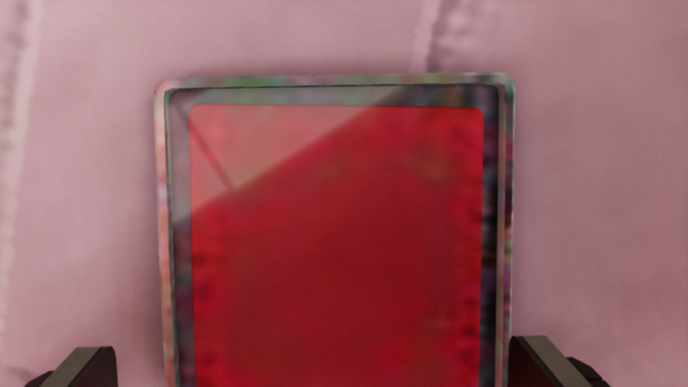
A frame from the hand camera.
Looking at the spot at (107, 36) and the spot at (62, 367), what sits nearer the lens is the spot at (62, 367).
The distance from the spot at (500, 6) to the spot at (15, 97) is five inches.
The spot at (531, 235) lies at roughly six inches from the camera.
From where the picture was taken, the spot at (683, 379) is about seven inches away.
